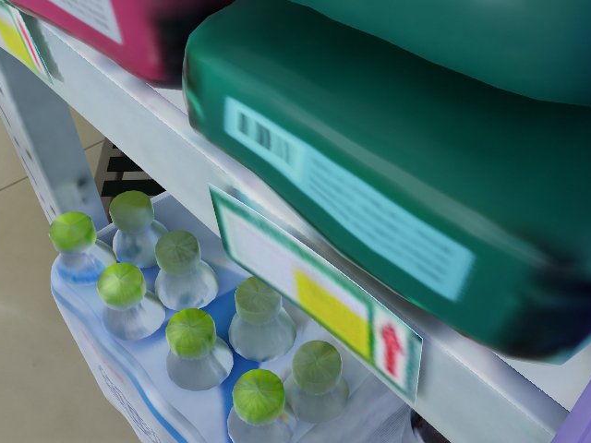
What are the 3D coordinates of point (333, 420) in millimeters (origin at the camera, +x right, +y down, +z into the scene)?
(24, 126, 408)

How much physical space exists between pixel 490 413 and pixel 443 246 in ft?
0.182

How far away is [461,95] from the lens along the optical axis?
17.5cm

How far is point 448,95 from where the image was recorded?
0.175m

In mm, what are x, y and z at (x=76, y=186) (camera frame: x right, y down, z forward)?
(-167, -26, 498)

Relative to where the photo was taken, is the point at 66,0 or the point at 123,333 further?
the point at 123,333

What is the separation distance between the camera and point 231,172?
231mm

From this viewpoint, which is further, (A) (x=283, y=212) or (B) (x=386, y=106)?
(A) (x=283, y=212)

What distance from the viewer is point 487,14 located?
144mm

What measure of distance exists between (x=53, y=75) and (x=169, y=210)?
0.217 metres

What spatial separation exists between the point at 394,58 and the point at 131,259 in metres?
0.347

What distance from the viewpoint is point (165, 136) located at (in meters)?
0.254

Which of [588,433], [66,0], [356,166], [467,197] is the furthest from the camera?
[66,0]

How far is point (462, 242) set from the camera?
0.517ft

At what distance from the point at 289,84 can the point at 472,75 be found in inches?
2.10

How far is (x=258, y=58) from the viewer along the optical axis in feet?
0.645

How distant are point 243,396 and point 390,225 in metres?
0.232

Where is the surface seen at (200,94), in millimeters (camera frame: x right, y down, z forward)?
(-31, -42, 216)

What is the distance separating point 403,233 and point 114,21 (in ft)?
0.446

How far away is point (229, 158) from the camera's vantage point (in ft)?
0.773

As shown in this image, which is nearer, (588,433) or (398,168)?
(588,433)

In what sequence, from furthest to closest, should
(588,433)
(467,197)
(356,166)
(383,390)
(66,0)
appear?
(383,390) > (66,0) > (356,166) > (467,197) > (588,433)

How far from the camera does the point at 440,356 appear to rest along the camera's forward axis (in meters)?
0.187
